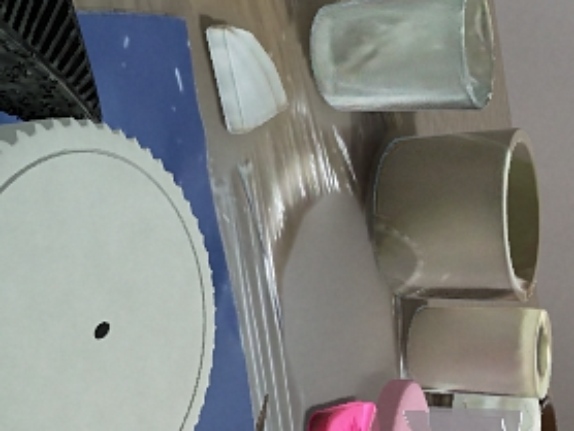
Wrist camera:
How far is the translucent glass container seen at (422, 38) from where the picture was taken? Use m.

0.334m.

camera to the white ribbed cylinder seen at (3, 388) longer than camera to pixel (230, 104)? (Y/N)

N

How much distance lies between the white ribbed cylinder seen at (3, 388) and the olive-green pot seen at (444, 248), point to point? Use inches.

approx 11.3in

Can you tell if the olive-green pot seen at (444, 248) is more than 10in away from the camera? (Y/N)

Y

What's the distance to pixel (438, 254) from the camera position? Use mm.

About 408mm from the camera.

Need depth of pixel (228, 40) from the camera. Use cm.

Close to 28.9cm.

